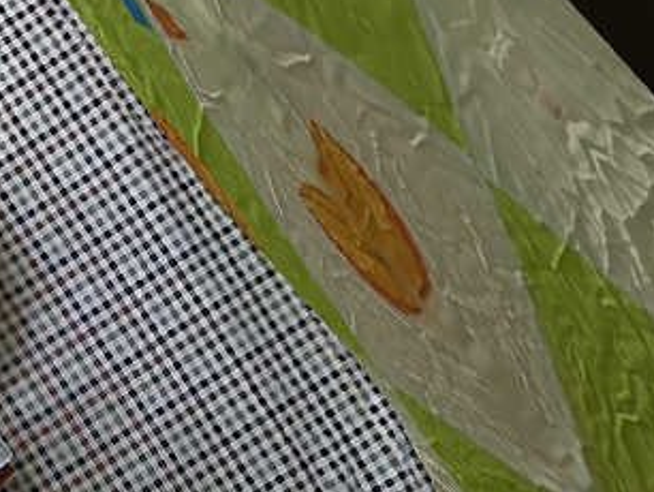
### For point (605, 133) and point (398, 125), which is farther from the camera?
A) point (398, 125) B) point (605, 133)
A

### For point (556, 255) and point (603, 471), which is farther from the camera?
A) point (556, 255) B) point (603, 471)
B

### What's the range from the camera to point (569, 202)?
A) 1.4 m B) 2.9 m C) 2.0 m D) 4.1 m
A

